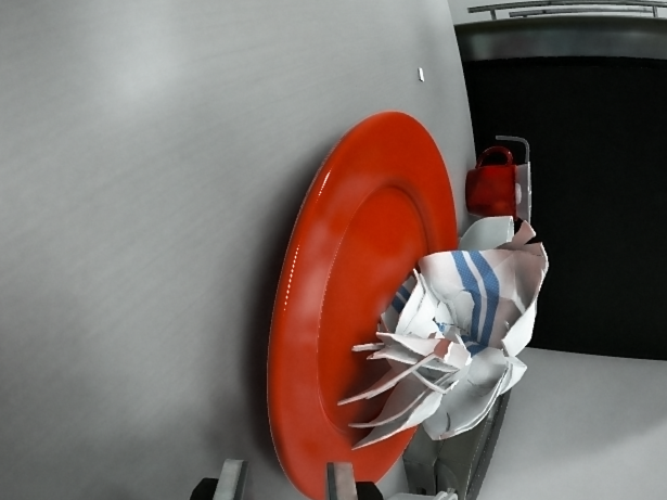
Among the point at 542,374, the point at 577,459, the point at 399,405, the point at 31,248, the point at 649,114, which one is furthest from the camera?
the point at 542,374

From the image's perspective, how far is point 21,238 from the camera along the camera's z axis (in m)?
0.075

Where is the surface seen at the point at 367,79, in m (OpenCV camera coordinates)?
(0.025, -0.120, 0.234)

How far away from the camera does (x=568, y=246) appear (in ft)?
2.032

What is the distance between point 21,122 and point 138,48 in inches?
1.94

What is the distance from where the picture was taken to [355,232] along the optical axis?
0.649ft

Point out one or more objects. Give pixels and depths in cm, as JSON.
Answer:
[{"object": "striped cloth", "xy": [473, 306], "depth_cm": 25.7}, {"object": "red container", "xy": [497, 182], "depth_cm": 46.4}, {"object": "grey tray", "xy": [453, 474], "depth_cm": 37.2}]

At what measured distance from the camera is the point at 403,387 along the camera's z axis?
0.815 ft

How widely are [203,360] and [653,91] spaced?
700 millimetres

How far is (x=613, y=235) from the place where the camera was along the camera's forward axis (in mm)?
554

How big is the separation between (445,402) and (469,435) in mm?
205

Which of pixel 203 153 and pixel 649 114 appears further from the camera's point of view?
pixel 649 114

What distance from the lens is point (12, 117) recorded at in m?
0.067

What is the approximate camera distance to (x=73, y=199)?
0.290ft

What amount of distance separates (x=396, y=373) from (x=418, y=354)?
0.091ft

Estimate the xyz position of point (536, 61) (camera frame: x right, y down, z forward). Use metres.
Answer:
(0.345, -0.307, 0.476)

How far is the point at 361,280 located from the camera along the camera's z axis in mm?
209

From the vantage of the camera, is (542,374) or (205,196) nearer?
(205,196)
